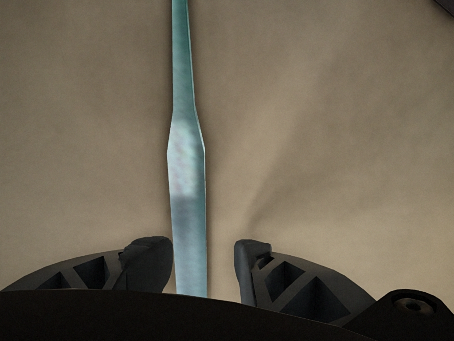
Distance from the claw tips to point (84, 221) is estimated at 36 millimetres.
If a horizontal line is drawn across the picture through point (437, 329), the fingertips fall above it.
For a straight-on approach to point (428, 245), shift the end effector 69 millimetres right and 3 millimetres up.
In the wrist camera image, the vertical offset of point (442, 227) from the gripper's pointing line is 9 millimetres up.
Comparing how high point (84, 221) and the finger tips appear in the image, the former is higher.
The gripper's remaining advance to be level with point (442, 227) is 10 millimetres.
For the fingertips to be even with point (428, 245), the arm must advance 11 millimetres.
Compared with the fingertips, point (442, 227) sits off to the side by 72 millimetres right.
